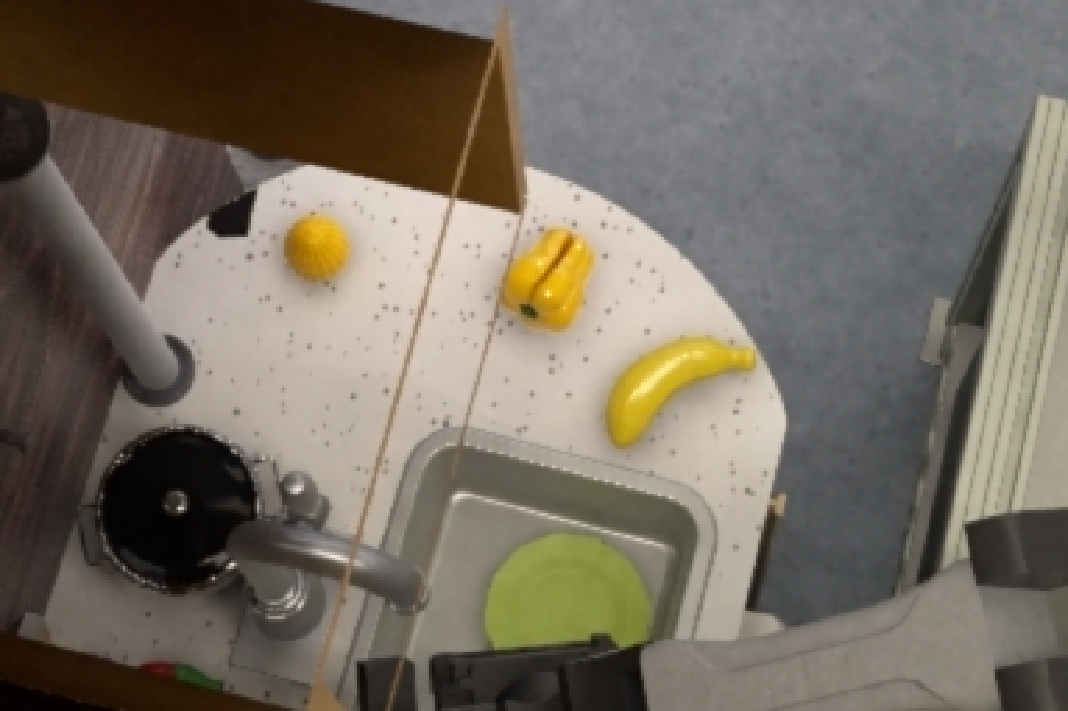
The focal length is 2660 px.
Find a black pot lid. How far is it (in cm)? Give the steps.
Pixel: (151, 508)
Edges: (136, 582), (216, 432)
Size in the image = sqrt((216 - 136)^2 + (582 - 432)^2) = 170 px
Real size ≈ 9.7 cm
Distance from the camera = focal length * real size / size in the image = 2660 * 9.7 / 170 = 151.8 cm
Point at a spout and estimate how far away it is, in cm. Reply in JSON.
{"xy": [257, 539], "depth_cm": 133.3}
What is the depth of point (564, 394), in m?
1.58
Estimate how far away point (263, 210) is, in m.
1.63
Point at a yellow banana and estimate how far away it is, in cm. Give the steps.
Pixel: (645, 383)
Edges: (605, 420), (724, 346)
Size in the image = sqrt((724 - 605)^2 + (420 - 346)^2) = 140 px
Real size ≈ 8.2 cm
Distance from the camera = focal length * real size / size in the image = 2660 * 8.2 / 140 = 155.8 cm
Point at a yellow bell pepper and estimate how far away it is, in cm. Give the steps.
Pixel: (561, 260)
Edges: (533, 328), (562, 229)
Size in the image = sqrt((562 - 533)^2 + (328 - 229)^2) = 103 px
Real size ≈ 6.1 cm
Distance from the camera = focal length * real size / size in the image = 2660 * 6.1 / 103 = 157.5 cm
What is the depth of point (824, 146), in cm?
220.8
